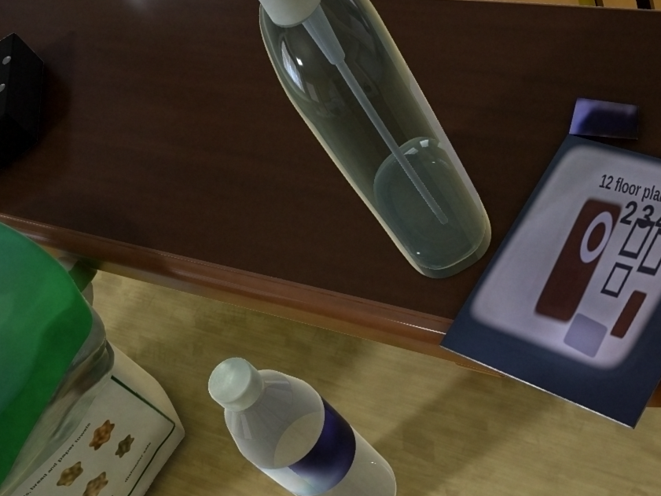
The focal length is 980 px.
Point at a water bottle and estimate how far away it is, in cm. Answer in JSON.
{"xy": [347, 476], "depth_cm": 67.0}
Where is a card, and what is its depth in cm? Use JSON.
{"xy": [611, 121], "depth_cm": 63.5}
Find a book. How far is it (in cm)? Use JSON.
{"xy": [622, 252], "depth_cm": 58.6}
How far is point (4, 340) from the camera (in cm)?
65.5
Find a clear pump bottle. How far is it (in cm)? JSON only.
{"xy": [332, 82], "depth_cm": 47.8}
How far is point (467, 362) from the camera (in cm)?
62.8
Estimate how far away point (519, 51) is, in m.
0.695
